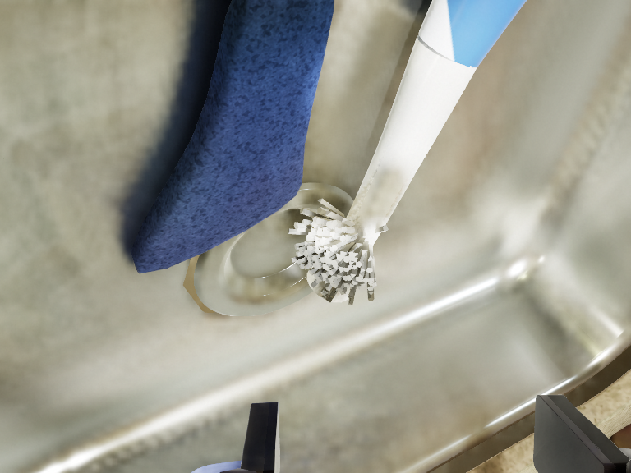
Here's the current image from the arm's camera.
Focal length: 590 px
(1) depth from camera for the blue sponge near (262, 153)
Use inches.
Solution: ~11 in
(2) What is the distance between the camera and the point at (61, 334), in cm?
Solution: ~33 cm
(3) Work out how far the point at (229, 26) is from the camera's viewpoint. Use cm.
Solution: ~24 cm
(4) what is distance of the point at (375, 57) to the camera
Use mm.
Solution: ~302 mm
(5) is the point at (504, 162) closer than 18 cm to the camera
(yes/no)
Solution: No
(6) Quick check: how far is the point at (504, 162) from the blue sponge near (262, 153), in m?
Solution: ~0.22 m
